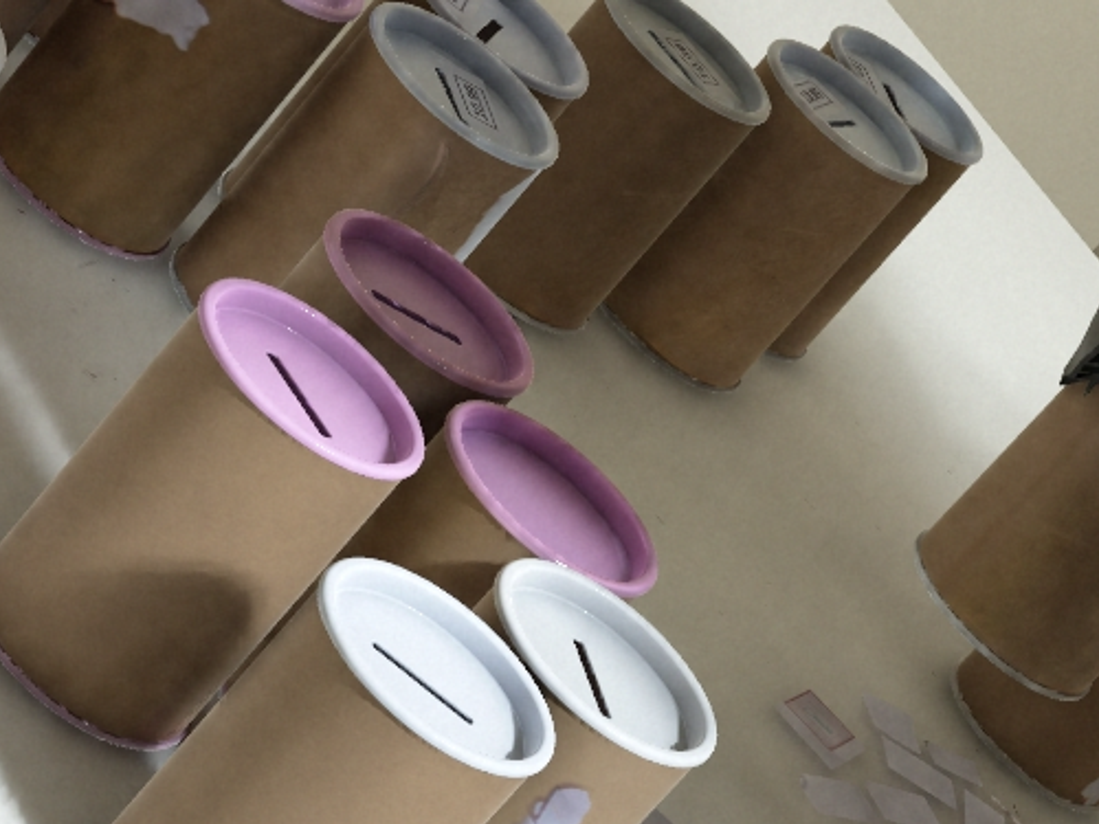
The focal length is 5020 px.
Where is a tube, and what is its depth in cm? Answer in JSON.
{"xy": [258, 814], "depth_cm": 122.5}
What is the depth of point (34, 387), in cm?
145.2
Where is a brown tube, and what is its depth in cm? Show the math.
Position in the image: (185, 605)
Edge pixels: (68, 461), (270, 632)
Span in pixels = √((270 - 68)² + (632 - 461)²) = 265 px
Actual span ≈ 7.0 cm
Distance = focal length × actual span / span in pixels = 5020 × 7.0 / 265 = 132.6 cm
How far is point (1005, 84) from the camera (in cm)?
286.8
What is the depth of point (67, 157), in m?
1.534
